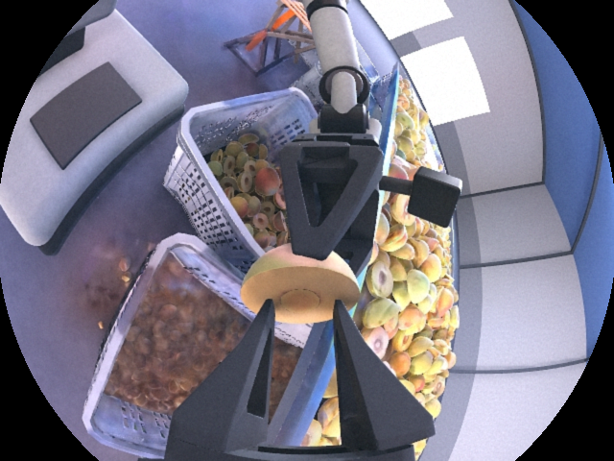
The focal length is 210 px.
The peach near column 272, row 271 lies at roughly 8.9cm from the camera.
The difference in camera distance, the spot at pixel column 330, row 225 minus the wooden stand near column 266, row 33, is -49.6cm.
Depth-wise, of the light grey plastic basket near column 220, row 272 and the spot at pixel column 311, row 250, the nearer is the spot at pixel column 311, row 250.
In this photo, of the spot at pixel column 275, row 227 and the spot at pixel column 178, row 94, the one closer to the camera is the spot at pixel column 178, row 94.
